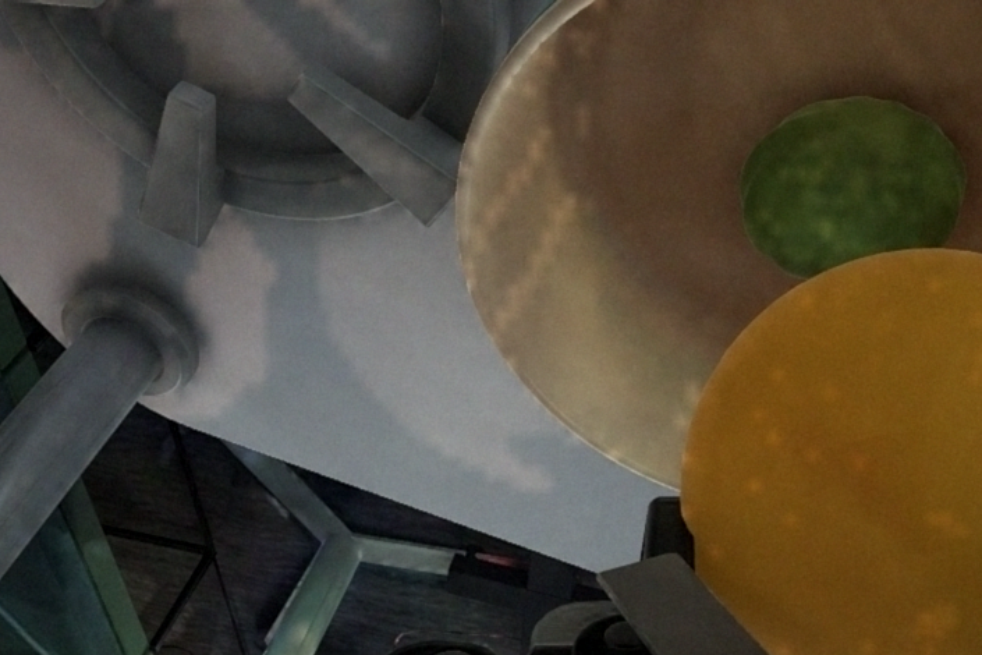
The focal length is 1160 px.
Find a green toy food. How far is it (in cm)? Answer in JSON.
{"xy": [881, 173], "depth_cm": 22.1}
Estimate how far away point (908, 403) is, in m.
0.129
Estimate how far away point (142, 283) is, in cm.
36.2
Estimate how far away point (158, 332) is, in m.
0.363
